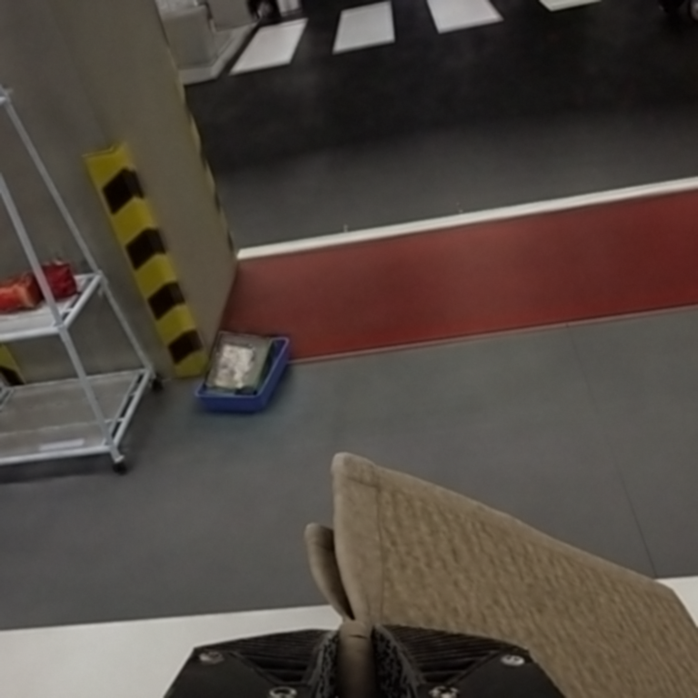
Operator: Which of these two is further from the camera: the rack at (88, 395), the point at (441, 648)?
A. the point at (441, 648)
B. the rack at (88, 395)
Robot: B. the rack at (88, 395)
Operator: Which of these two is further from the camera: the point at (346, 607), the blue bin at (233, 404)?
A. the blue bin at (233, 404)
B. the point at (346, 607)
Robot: A. the blue bin at (233, 404)
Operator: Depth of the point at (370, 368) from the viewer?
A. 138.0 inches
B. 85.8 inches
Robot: B. 85.8 inches
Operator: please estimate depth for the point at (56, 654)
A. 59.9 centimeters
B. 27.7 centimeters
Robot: A. 59.9 centimeters
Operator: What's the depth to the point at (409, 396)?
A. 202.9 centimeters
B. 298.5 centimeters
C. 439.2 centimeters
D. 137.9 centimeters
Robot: A. 202.9 centimeters
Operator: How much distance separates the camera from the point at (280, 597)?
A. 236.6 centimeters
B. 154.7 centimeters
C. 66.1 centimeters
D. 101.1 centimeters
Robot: B. 154.7 centimeters
